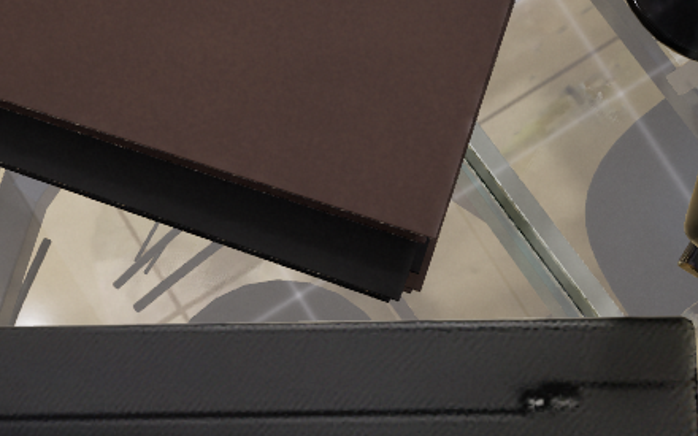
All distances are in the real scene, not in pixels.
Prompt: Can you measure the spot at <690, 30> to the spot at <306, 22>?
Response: 27.1 centimetres

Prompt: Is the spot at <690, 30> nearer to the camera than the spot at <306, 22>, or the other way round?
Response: The spot at <306, 22>

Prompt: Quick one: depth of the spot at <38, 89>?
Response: 39.3 centimetres

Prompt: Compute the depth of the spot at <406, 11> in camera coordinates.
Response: 41.3 centimetres

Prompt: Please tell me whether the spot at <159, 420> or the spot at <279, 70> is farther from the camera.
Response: The spot at <279, 70>

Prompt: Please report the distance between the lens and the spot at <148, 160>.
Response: 42.2 centimetres

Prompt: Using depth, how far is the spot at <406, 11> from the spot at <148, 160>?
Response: 13.8 centimetres

